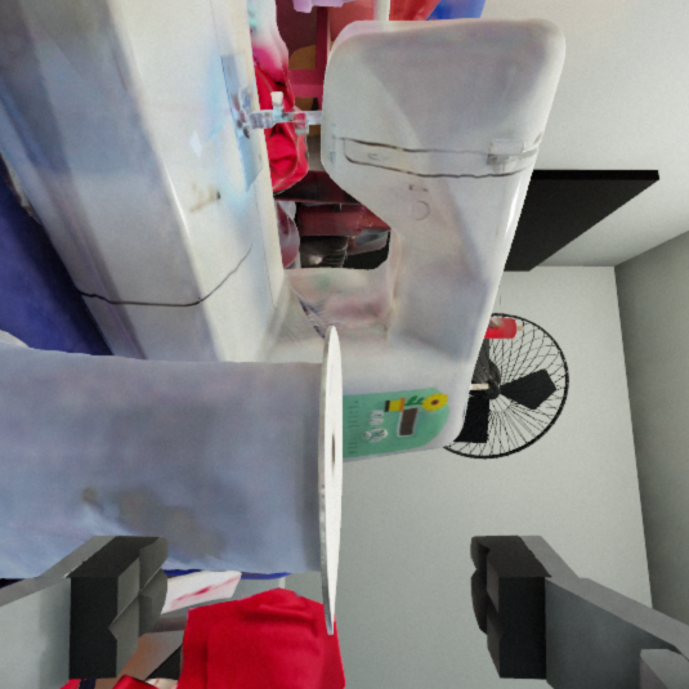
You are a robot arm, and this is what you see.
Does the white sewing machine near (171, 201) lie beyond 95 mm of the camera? Yes
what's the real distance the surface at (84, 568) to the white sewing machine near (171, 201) 181 mm
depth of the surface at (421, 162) 217 mm
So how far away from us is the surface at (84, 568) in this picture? 74 mm
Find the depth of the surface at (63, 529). 134 mm
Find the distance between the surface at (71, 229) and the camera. 220 mm
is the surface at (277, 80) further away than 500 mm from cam No
